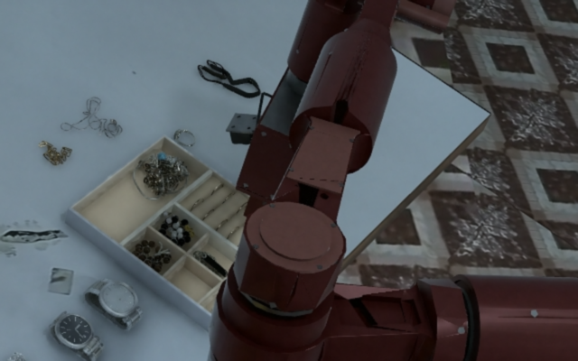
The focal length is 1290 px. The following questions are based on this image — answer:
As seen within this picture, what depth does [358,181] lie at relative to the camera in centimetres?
141.5

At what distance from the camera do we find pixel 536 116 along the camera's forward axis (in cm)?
278.7

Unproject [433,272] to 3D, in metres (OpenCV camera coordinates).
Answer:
(0.268, 0.170, 2.399)

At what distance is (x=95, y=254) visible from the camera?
1.253m

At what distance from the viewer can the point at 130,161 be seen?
131.5 centimetres

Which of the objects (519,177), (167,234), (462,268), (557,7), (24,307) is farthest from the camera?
(557,7)

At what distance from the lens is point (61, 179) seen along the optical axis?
1307mm

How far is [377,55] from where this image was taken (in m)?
0.945

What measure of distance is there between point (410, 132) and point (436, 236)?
0.996 m

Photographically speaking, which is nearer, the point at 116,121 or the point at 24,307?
the point at 24,307

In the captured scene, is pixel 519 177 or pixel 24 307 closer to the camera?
pixel 24 307

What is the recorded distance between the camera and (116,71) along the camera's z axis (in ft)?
4.707

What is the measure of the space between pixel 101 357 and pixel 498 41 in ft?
6.350

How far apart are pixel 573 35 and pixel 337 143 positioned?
89.27 inches

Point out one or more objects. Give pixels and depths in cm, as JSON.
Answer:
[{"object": "silver watch", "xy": [107, 300], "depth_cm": 118.6}, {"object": "black hair tie", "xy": [222, 69], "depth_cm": 147.1}, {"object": "beaded jewelry", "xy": [189, 235], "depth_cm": 128.3}, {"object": "dark beaded bracelets", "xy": [151, 245], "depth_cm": 126.4}]

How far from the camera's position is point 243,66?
1495 mm

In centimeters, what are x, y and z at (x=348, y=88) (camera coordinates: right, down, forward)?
(4.1, -6.4, 90.1)

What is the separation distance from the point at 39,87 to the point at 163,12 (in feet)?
0.680
